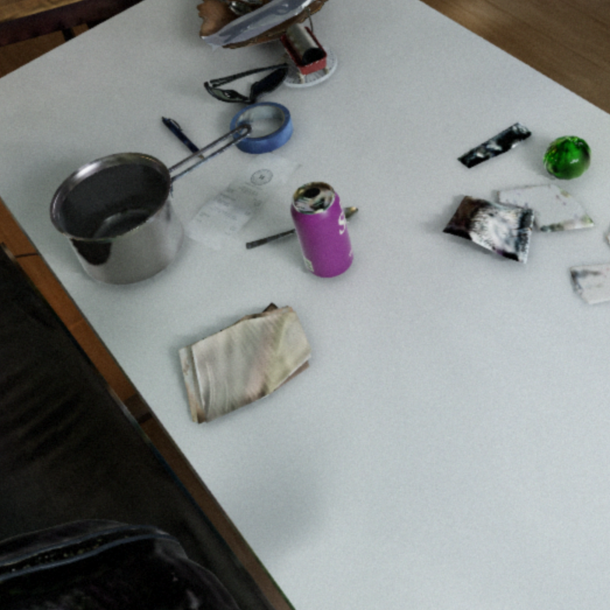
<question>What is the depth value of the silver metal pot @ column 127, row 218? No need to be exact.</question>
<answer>5 ft</answer>
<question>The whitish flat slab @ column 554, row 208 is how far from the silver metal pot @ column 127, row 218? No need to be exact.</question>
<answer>2 ft</answer>
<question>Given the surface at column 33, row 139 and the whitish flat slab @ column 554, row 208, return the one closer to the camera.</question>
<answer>The whitish flat slab @ column 554, row 208</answer>
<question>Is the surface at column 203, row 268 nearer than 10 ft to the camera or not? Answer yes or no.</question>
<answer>Yes</answer>
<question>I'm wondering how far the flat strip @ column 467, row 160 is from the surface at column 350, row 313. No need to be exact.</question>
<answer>1 ft</answer>
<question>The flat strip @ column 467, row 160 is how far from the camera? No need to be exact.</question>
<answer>5 ft</answer>
